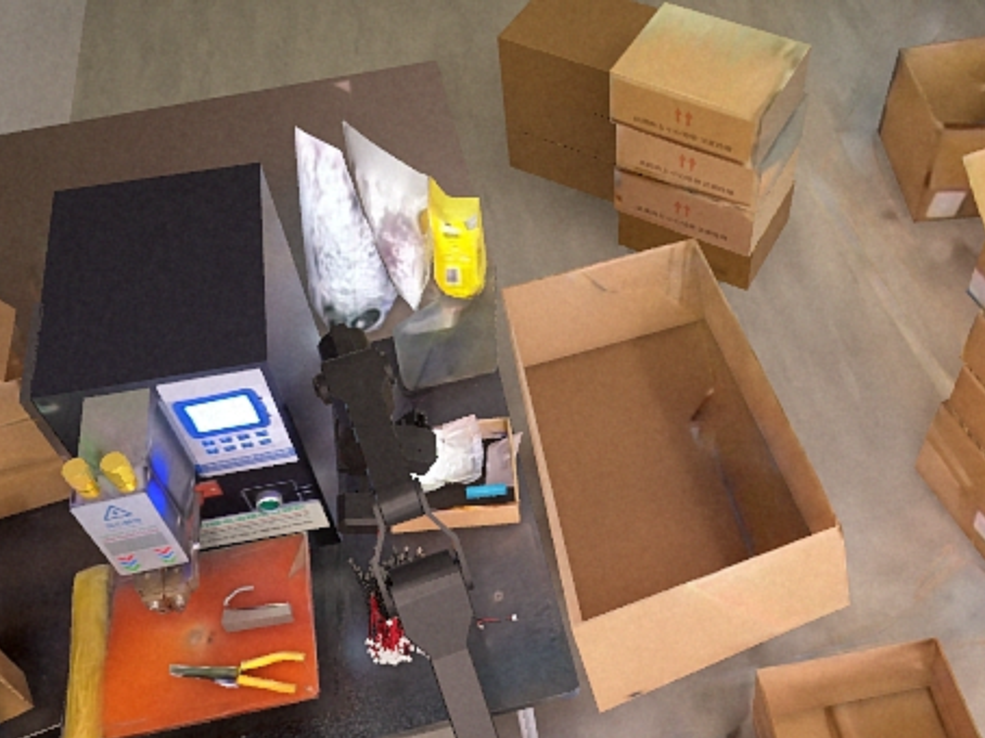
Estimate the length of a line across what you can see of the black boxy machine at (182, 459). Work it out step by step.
Physical span ≈ 59.1 cm
Edges: (146, 178), (217, 718)
Apparent span = √((217 − 146)² + (718 − 178)²) = 545 px
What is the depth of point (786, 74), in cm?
220.0
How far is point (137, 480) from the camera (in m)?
1.004
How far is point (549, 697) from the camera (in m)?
1.260
